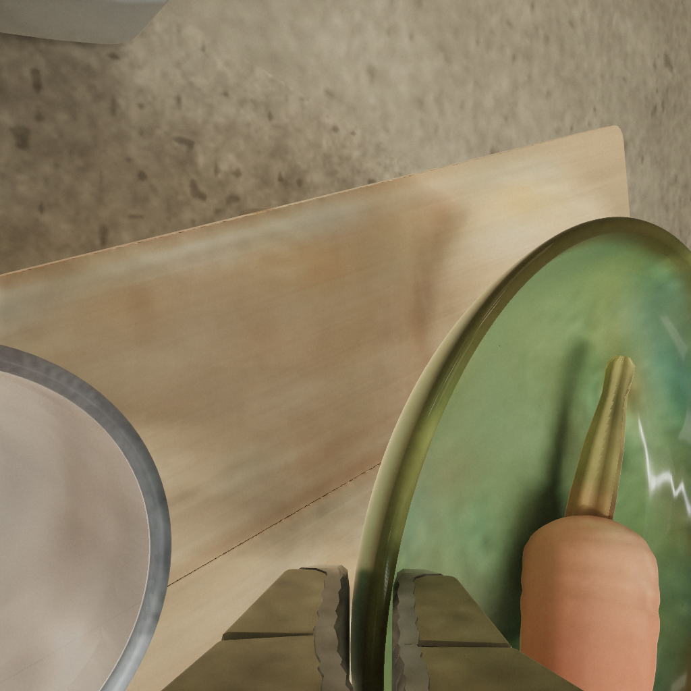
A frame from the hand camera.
Has point (235, 516) got more than 0.1 m of space between it and the camera?
(A) Yes
(B) No
=> A
How far back from the lens is the orange tapered cylinder located at (565, 606)?
(A) 0.37 m
(B) 0.10 m
(C) 0.05 m
(D) 0.19 m
=> D
Please determine how far apart the orange tapered cylinder located at (565, 606) and point (208, 629) are.
(A) 0.35 m
(B) 0.67 m
(C) 1.29 m
(D) 0.18 m
=> D
How far does point (163, 648) lie from the point of view of this shot?
(A) 0.46 m
(B) 0.29 m
=> B
Quick one: point (208, 629) nearer the lens than point (434, 347)?
(A) No
(B) Yes
=> B
Checking: how far is point (658, 342) from my camera right now?
(A) 0.24 m
(B) 0.37 m
=> A
I'd like the distance from the camera to point (109, 364).
(A) 0.40 m
(B) 0.27 m
(C) 0.17 m
(D) 0.11 m
=> B
